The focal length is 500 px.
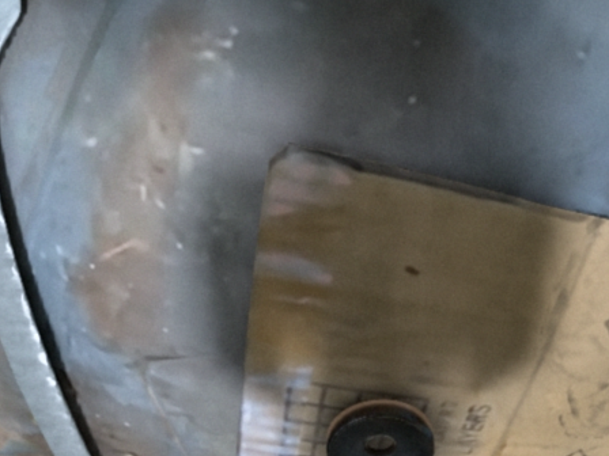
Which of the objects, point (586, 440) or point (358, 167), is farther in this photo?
point (586, 440)

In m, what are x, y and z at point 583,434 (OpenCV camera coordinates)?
(0.118, 0.089, 0.175)

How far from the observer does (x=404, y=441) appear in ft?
0.579

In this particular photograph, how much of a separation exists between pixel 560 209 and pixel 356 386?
9.5cm

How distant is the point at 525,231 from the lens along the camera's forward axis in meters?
0.147

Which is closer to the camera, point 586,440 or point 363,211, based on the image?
point 363,211

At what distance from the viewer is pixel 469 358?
0.543 feet

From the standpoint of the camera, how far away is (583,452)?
0.587ft

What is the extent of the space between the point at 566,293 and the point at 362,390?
82 mm

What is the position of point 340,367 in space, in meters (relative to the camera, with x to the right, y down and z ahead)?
(0.012, 0.049, 0.171)

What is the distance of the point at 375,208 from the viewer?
14.9 centimetres

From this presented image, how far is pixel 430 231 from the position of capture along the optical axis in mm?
150

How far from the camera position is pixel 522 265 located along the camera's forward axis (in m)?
0.151

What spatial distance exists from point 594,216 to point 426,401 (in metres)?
0.091

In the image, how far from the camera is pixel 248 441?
0.188 meters

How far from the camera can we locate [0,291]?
164mm

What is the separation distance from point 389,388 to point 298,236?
0.067 meters

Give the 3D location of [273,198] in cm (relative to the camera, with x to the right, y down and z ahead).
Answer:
(-0.9, -0.9, 15.1)

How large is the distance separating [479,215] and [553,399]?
8.7cm

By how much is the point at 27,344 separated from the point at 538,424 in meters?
0.207
